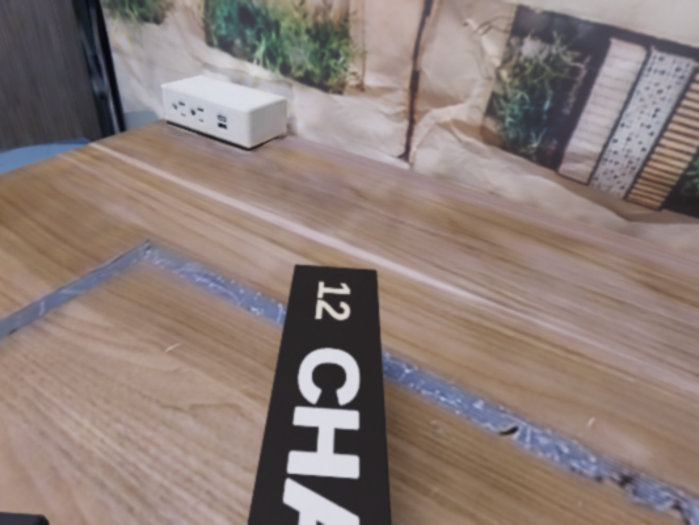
Out of the black box at pixel (295, 482) and the white box at pixel (202, 100), which is closer in? Return JSON.
=> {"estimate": "black box"}
Does point (286, 445) appear closer to the camera than point (150, 192) in this picture? Return JSON.
=> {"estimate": true}
depth check: point (365, 166) vs point (443, 292), which is farther
Return JSON.
=> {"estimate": "point (365, 166)"}
